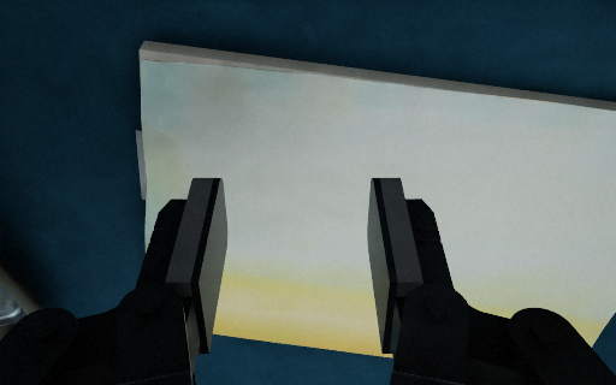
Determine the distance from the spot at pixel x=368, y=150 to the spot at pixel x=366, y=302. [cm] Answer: about 8.4 centimeters
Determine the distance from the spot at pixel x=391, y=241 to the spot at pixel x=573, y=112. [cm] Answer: about 13.0 centimeters
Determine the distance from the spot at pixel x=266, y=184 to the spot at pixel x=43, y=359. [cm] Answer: about 15.3 centimeters
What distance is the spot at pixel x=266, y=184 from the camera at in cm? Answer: about 26.0 centimeters
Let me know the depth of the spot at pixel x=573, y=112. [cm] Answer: about 23.5 centimeters
